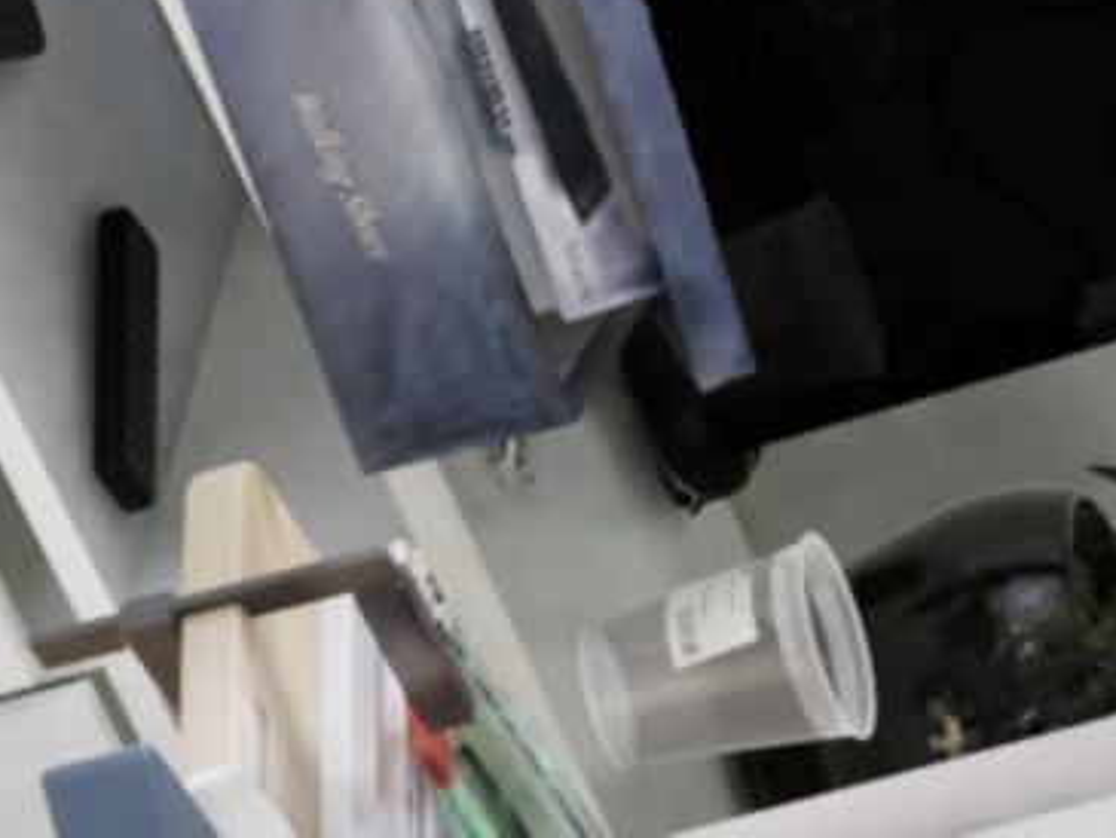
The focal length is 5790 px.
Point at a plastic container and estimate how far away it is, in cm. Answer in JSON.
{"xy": [720, 683], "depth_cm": 313.1}
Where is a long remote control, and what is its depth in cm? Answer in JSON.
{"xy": [133, 347], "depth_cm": 318.5}
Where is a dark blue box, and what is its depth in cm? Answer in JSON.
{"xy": [316, 142], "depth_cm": 287.7}
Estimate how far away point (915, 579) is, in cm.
336.1
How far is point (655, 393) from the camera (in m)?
3.313
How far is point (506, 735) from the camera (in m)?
2.486
